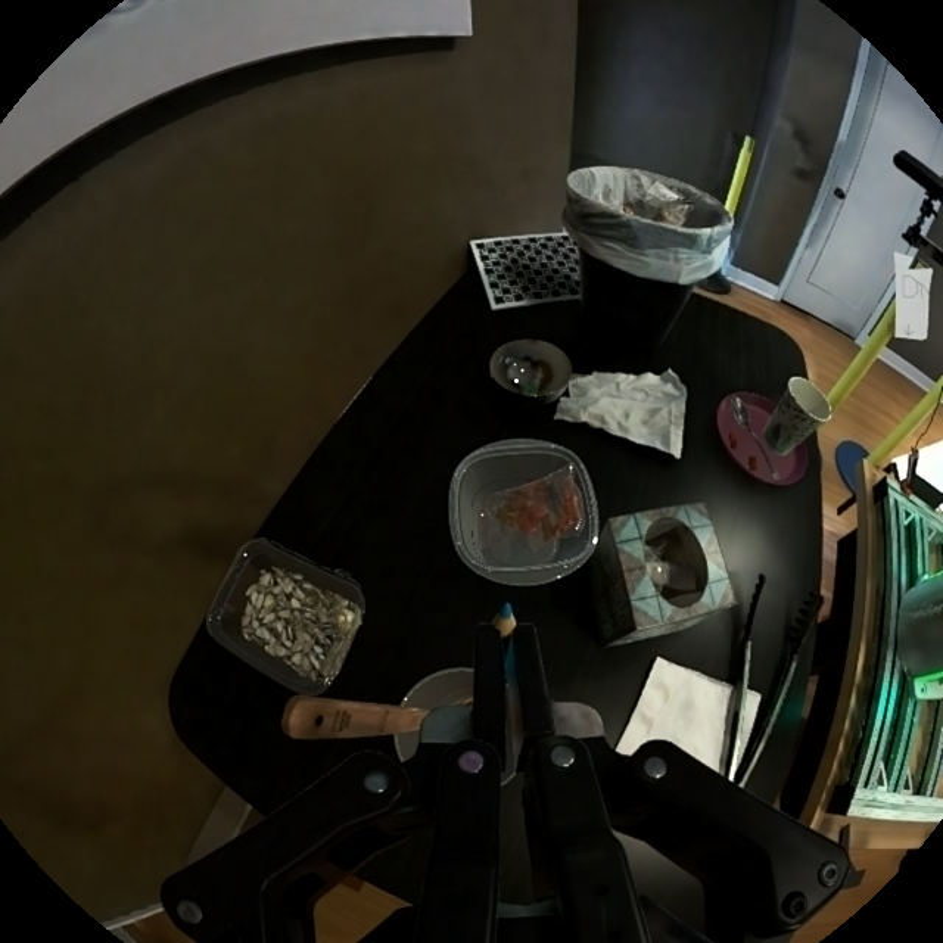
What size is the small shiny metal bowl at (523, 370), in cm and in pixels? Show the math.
True size: about 12.3 cm
Edge pixels: (491, 372), (571, 372)
Size in the image = 571 - 491 = 80 px
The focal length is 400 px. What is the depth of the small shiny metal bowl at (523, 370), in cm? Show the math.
Depth = focal length * true size / size in the image = 400 * 12.3 / 80 = 61.5 cm
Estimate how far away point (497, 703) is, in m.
0.08
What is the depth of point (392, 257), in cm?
58.3
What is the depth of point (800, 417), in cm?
45.7
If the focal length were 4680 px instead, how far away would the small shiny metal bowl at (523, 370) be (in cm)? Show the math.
Depth = focal length * true size / size in the image = 4680 * 12.3 / 80 = 719.5 cm
